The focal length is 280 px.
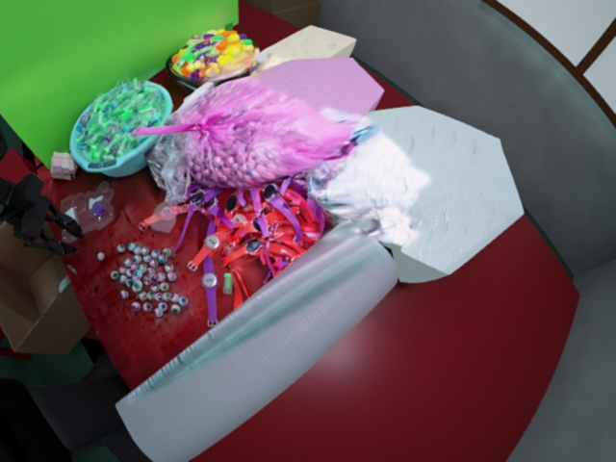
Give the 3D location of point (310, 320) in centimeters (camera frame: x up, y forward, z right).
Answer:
(-12.7, 37.7, 0.3)

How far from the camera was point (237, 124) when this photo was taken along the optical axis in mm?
496

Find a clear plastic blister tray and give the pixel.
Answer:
(88, 225)

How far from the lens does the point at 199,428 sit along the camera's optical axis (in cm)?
30.2

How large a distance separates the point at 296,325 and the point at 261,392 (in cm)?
11.1

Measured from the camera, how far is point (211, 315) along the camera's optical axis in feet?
1.702

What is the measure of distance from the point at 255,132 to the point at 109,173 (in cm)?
42.0

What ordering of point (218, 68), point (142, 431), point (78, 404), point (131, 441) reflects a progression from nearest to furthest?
point (142, 431) < point (78, 404) < point (218, 68) < point (131, 441)

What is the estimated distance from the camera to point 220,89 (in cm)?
53.4

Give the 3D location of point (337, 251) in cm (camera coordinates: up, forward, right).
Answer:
(-3.2, 43.1, 4.6)

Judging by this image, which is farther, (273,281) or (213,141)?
(213,141)

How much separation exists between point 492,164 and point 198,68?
0.768 meters

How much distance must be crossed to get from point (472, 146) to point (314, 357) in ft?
1.659

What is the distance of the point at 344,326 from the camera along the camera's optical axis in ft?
1.305

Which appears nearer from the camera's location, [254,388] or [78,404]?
[254,388]

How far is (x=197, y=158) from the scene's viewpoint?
0.512 m

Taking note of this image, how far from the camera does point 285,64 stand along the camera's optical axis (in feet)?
1.847

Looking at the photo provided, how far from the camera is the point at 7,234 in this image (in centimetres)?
58.3

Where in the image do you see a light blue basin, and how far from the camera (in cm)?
[118, 168], 55.6 cm
